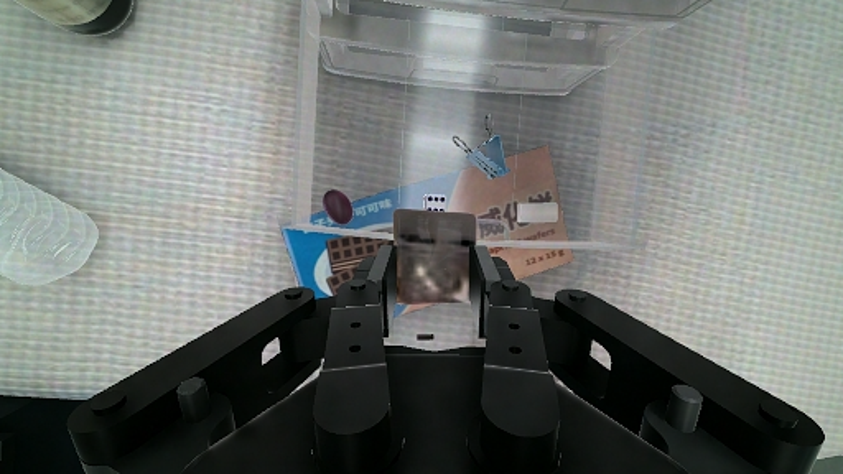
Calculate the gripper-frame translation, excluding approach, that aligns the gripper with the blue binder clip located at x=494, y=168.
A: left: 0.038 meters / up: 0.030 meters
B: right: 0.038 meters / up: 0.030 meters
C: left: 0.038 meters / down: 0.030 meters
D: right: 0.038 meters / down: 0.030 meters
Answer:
B
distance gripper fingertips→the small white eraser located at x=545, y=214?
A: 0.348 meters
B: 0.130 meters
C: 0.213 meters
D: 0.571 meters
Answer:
B
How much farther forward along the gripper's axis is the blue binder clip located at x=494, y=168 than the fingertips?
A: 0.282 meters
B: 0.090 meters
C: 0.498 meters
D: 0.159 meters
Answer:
B
